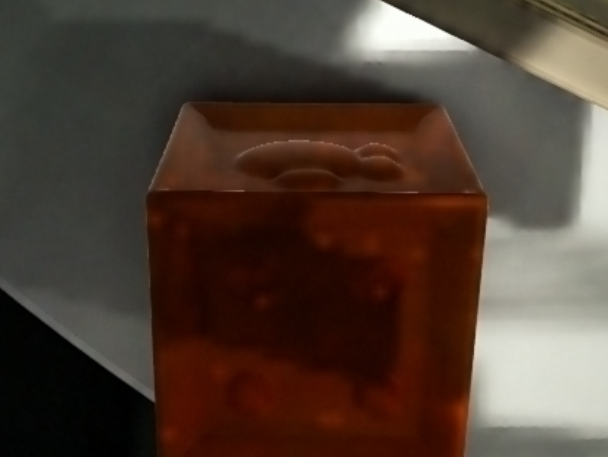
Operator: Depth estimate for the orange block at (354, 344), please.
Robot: about 17.1 cm
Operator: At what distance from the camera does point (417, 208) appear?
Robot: about 15.8 cm
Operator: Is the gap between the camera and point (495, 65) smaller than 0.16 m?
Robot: no
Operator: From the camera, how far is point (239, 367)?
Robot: about 17.3 cm
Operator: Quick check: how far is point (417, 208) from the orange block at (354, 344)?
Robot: about 2.8 cm
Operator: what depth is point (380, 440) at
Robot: about 17.8 cm
